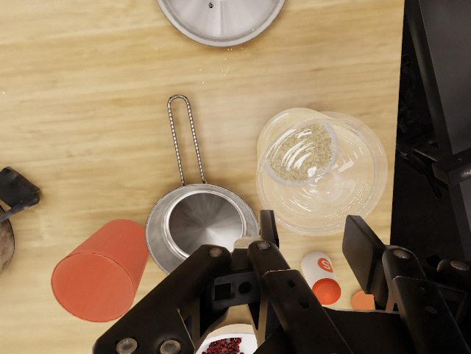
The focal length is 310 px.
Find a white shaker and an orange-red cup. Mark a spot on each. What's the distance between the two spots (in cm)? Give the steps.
White shaker: pixel (316, 273), depth ≈ 32.4 cm
Orange-red cup: pixel (84, 290), depth ≈ 31.6 cm
Offset across the image ≈ 23.6 cm
Depth offset = 32.4 - 31.6 = 0.8 cm
Total distance = sqrt(offset across the image^2 + depth offset^2) = sqrt(23.6^2 + 0.8^2) = 23.6 cm
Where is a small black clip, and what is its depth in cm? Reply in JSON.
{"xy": [9, 181], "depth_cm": 32.9}
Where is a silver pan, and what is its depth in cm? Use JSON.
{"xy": [220, 223], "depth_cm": 34.7}
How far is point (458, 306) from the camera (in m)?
0.112
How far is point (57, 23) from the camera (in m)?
0.289
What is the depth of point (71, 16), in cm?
28.7
